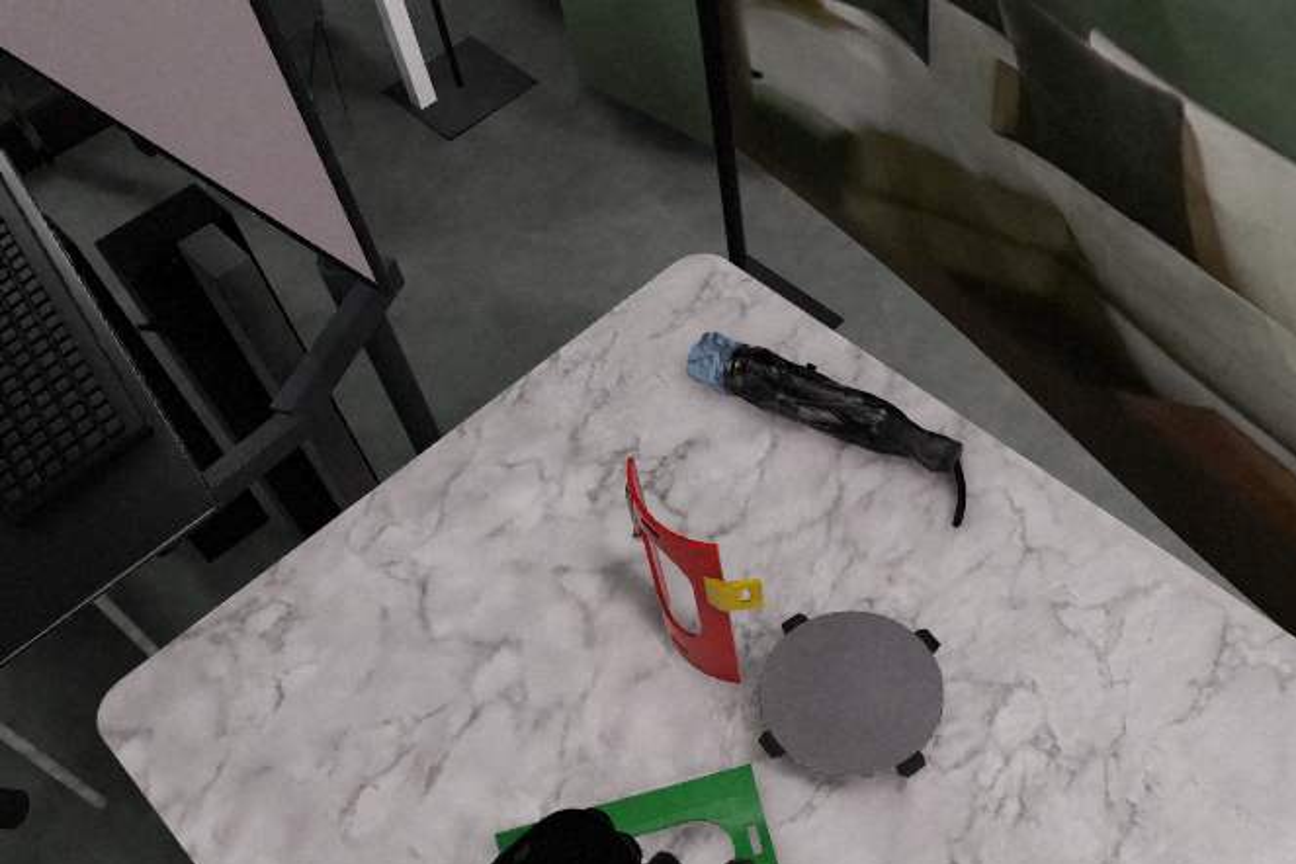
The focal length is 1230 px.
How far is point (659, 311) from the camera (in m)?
1.154
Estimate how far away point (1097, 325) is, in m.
1.271
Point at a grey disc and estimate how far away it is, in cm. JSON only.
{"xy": [837, 702], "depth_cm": 86.6}
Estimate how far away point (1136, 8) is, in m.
0.981
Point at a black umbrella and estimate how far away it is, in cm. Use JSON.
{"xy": [909, 440], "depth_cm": 100.9}
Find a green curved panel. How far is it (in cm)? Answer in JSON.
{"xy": [698, 802], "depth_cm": 87.3}
